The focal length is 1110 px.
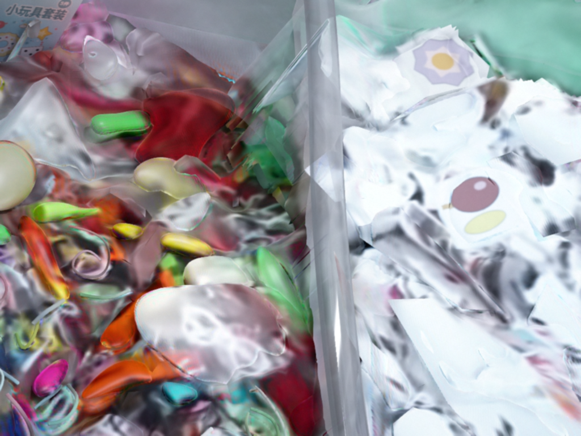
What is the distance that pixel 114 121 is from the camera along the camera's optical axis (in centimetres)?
85.1

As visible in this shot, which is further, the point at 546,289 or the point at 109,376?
the point at 546,289

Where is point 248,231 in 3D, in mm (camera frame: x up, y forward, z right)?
(-10, 811, -31)

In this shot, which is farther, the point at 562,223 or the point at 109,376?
the point at 562,223

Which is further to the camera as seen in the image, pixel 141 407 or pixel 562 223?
pixel 562 223

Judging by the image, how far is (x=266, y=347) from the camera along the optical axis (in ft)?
2.30

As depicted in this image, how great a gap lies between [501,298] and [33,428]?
0.31 metres

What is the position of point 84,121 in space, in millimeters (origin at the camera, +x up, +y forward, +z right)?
(75, 863, -159)

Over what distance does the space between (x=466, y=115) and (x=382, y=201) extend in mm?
140

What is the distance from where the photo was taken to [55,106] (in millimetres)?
800

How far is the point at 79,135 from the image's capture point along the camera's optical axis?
84.7 centimetres

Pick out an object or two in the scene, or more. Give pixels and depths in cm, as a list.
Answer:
- yellow oval toy (131, 231): 73.9 cm
- white packet (46, 133): 79.5 cm
- cream curved blob (154, 170): 79.5 cm

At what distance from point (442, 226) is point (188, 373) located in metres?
0.21

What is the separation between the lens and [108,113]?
883 mm

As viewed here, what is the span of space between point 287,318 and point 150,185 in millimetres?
149

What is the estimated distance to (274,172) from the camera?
879mm

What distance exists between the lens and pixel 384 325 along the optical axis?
2.250 ft

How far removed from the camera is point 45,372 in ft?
2.17
